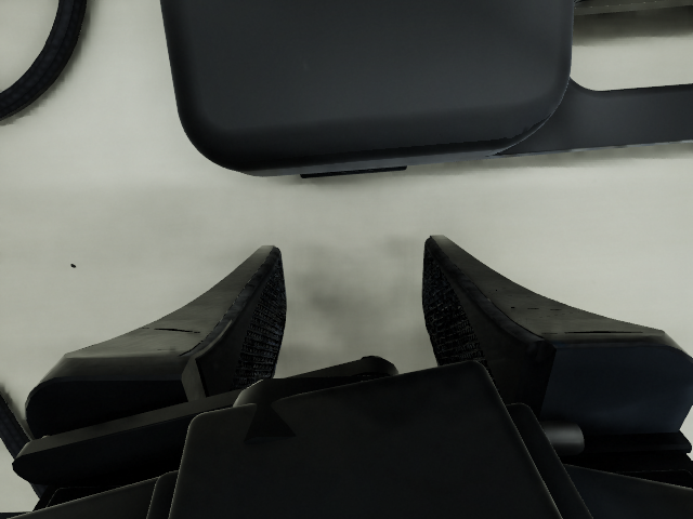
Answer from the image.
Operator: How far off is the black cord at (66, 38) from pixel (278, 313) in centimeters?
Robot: About 10.8 centimetres.
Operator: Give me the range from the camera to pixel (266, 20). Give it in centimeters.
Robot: About 8.1 centimetres.
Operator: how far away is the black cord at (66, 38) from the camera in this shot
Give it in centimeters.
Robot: About 12.9 centimetres.
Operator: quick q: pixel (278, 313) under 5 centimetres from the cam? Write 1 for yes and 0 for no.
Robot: 0
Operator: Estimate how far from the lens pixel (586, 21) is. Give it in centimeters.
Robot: About 13.3 centimetres.
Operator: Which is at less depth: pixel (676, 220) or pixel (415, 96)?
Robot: Pixel (415, 96).
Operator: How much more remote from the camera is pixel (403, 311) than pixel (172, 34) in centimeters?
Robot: About 7.1 centimetres.
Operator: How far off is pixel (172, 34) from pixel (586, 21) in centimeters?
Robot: About 12.5 centimetres.
